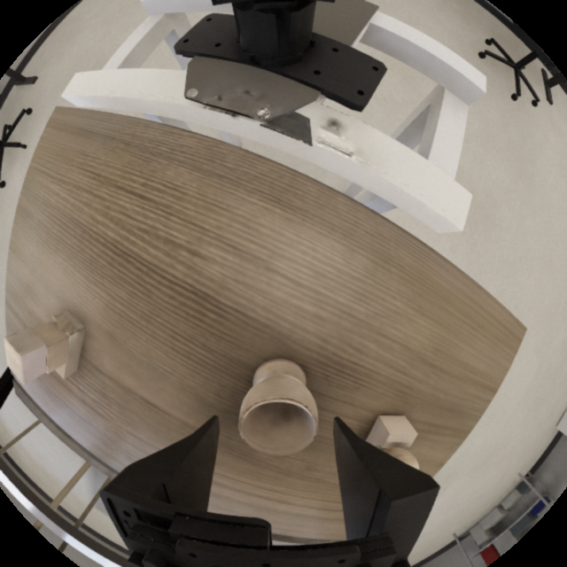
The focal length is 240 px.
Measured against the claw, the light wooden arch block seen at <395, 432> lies right.
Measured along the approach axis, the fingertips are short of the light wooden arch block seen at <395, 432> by three centimetres.
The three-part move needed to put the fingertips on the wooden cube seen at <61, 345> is eighteen centimetres to the left, three centimetres up and one centimetre forward.
